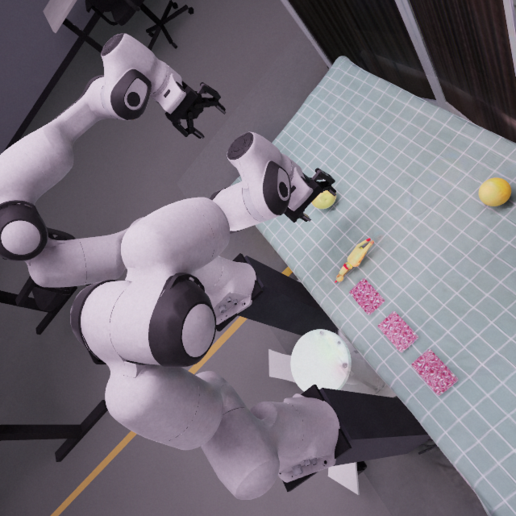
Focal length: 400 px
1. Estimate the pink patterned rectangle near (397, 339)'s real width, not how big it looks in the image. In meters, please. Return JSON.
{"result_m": 0.054}
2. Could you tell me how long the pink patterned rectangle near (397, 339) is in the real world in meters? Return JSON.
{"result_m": 0.084}
